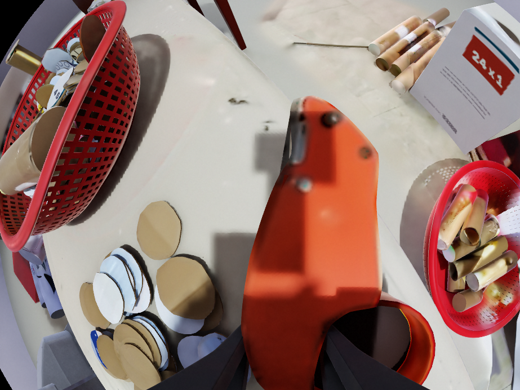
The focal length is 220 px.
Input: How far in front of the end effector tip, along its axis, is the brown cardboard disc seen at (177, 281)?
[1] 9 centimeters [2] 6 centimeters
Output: [2] 6 centimeters
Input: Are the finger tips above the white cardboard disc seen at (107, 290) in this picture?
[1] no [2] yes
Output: [1] no
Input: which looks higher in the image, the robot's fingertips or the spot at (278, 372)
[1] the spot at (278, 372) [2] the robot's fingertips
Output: [2] the robot's fingertips
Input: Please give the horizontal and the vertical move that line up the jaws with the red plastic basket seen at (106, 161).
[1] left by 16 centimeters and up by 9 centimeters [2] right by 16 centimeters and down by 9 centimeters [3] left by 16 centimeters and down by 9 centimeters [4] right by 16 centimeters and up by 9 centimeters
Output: [1] left by 16 centimeters and up by 9 centimeters
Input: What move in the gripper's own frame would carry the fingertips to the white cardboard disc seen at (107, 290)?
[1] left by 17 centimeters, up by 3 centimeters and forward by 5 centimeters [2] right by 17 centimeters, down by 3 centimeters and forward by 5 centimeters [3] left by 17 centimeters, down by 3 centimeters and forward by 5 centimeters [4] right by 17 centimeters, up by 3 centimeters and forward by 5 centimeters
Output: [3] left by 17 centimeters, down by 3 centimeters and forward by 5 centimeters
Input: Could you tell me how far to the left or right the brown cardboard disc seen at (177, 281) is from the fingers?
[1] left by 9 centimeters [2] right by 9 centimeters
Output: [1] left by 9 centimeters
